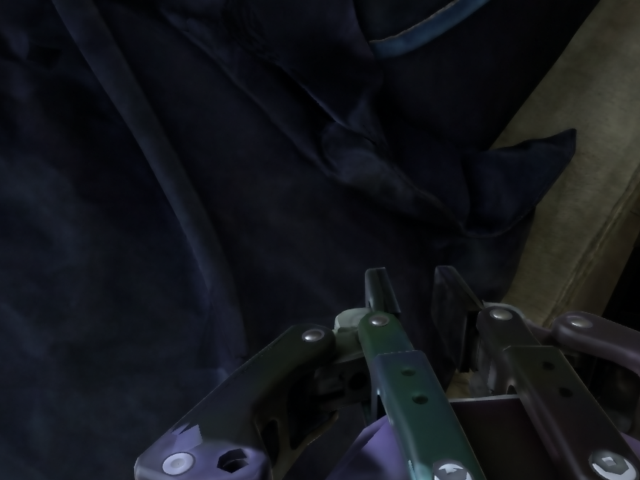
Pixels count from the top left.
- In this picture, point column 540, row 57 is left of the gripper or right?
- That's right.
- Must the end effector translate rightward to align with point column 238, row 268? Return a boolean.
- false
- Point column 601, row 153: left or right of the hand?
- I'd say right.
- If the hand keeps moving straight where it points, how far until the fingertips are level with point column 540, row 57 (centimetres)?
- 29.9 centimetres in the pointing direction.
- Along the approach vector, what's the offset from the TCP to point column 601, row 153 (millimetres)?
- 338 millimetres.
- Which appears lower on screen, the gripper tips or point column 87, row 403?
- In the photo, point column 87, row 403 appears lower than the gripper tips.
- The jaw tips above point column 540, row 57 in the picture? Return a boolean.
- False.
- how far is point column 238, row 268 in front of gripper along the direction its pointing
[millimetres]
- It's 121 millimetres.
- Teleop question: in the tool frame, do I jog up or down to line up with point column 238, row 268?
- Go down.
